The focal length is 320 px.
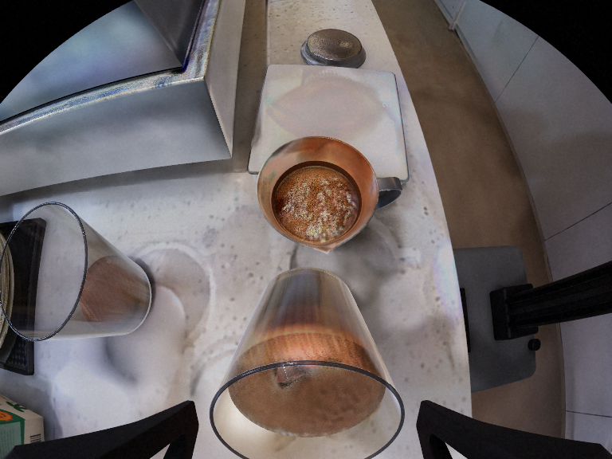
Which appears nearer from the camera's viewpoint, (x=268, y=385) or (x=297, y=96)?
(x=268, y=385)

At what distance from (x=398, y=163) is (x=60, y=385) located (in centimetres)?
33.3

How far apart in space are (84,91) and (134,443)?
17.5cm

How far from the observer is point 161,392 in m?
0.19

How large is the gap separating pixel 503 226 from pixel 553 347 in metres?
0.58

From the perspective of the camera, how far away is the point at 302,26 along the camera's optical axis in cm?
31.9

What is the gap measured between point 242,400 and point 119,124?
0.539ft

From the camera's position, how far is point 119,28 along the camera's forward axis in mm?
106

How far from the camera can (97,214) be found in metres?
0.24

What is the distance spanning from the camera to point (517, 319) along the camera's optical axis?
722 millimetres

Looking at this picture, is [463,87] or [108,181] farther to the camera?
[463,87]

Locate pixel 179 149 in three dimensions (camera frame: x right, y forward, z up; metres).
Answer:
(-0.082, 0.189, 0.052)

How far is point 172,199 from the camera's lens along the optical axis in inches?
9.48

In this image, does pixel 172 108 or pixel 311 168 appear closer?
pixel 172 108

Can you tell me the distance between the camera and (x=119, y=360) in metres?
0.20

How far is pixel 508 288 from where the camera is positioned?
786 mm

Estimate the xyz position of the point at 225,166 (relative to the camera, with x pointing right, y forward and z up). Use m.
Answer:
(-0.066, 0.251, 0.052)

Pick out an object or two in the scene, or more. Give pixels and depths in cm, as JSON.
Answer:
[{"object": "small steel espresso pitcher", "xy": [307, 190], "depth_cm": 20.9}, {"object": "coffee glass", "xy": [304, 382], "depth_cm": 12.3}]
